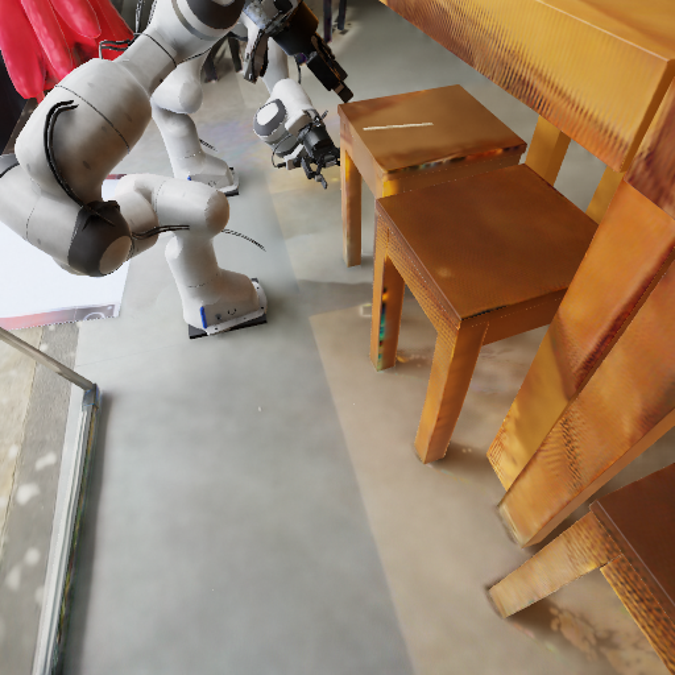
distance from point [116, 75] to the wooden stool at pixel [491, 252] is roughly 56.6 cm
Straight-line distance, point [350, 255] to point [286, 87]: 49.3 cm.
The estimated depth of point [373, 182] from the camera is 90.7 cm.
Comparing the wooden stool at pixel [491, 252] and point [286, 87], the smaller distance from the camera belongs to the wooden stool at pixel [491, 252].
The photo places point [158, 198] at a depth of 92.2 cm.
